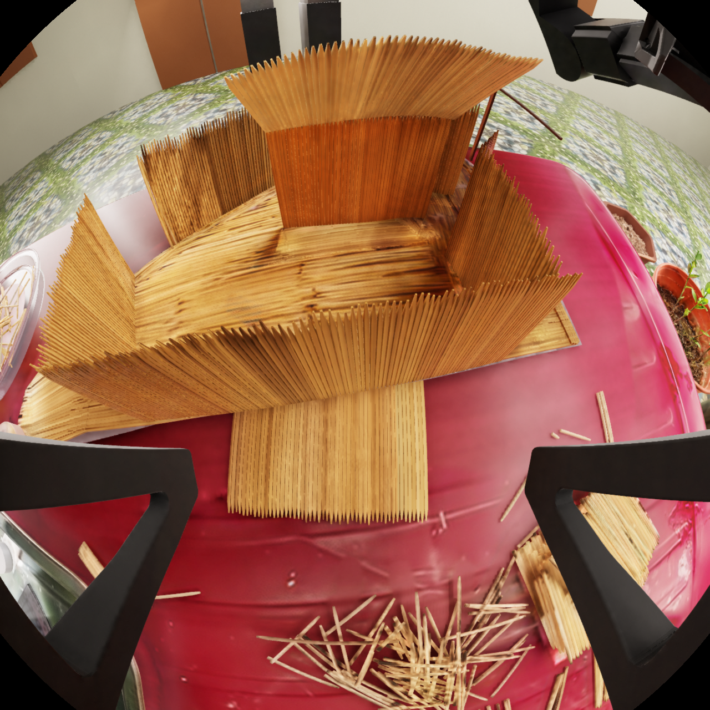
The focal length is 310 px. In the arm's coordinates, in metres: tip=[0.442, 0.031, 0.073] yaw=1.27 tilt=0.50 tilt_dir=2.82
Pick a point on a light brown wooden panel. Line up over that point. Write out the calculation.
Light brown wooden panel: pixel (292, 442)
Going straight down, the gripper lands at: (359, 480)
Error right in the image ≈ -0.025 m
Error up in the image ≈ 0.014 m
Image right, in the arm's axes = (cos(yaw), sin(yaw)) = (cos(1.27), sin(1.27)) = (0.296, 0.955)
Image up, in the arm's axes = (-sin(yaw), cos(yaw)) = (-0.955, 0.296)
Move = error right × image right + error up × image up = -0.025 × (0.296, 0.955) + 0.014 × (-0.955, 0.296) = (-0.021, -0.020) m
Target = tip + move = (0.442, 0.031) + (-0.021, -0.020) = (0.421, 0.011) m
Length of the move = √((-0.021)² + (-0.020)²) = 0.029 m
Lined up already (within 0.02 m)? 0.029 ≥ 0.02, so no
